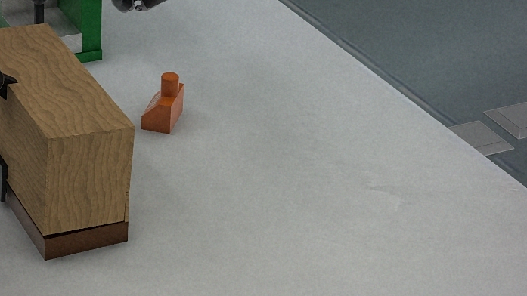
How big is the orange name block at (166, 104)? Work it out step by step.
Actual span ≈ 4.7 cm
Endpoints: (153, 131), (179, 78)
Apparent span = √((179 - 153)² + (131 - 78)²) = 59 px
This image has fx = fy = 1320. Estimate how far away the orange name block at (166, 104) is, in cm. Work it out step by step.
Distance from the camera = focal length · actual span / apparent span = 1320 · 4.7 / 59 = 105.2 cm
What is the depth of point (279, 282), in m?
0.904
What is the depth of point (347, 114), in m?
1.107
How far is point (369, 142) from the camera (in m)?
1.071
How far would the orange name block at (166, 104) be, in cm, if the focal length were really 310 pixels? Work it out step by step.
Distance from the camera = focal length · actual span / apparent span = 310 · 4.7 / 59 = 24.7 cm
